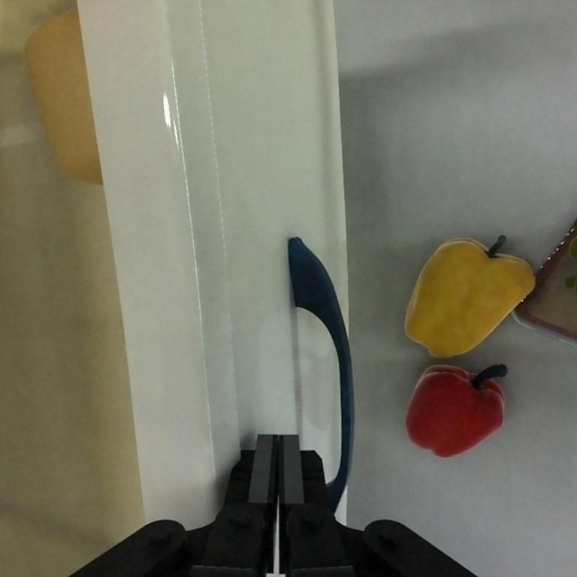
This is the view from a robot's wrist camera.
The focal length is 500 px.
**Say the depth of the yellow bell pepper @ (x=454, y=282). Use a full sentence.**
The distance from the camera to the yellow bell pepper @ (x=454, y=282) is 0.327 metres.

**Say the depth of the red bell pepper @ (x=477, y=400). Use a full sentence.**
The distance from the camera to the red bell pepper @ (x=477, y=400) is 0.343 metres.

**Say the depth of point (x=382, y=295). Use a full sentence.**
The distance from the camera to point (x=382, y=295) is 0.413 metres.

